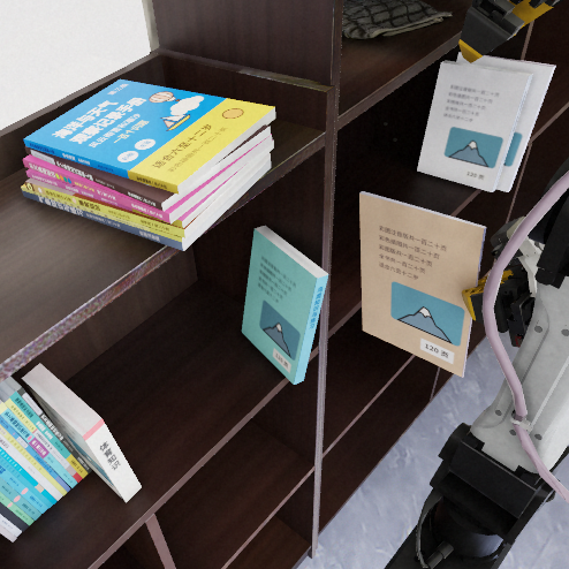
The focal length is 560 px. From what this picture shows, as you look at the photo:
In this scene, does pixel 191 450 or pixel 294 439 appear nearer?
pixel 191 450

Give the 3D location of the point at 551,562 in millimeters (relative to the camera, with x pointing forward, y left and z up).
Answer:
(1558, -649, -714)

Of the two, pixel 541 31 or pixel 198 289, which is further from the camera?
pixel 541 31

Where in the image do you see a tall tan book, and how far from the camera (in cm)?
[427,303], 84.0 cm

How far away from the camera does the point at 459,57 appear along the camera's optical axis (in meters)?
1.209

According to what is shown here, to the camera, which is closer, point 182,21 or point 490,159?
point 182,21

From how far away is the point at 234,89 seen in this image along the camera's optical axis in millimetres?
754

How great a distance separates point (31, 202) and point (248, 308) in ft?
1.367

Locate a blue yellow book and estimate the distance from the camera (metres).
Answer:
(116, 119), 0.621 metres

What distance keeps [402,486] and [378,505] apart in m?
0.095

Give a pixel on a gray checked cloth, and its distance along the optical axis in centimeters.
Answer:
(392, 15), 93.1 centimeters

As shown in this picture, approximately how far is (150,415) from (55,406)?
233 mm

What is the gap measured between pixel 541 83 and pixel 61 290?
98.8 cm

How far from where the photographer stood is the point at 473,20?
2.491 ft

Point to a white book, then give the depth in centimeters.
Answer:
(485, 113), 120.9 centimeters

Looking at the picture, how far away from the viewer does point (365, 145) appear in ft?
4.661

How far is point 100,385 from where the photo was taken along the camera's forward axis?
89.0 centimetres

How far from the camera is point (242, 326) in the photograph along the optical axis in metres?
0.969

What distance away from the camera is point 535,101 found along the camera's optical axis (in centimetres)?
117.0

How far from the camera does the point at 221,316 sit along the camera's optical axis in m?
1.012

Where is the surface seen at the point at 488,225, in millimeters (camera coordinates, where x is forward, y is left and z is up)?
(1624, -505, 147)
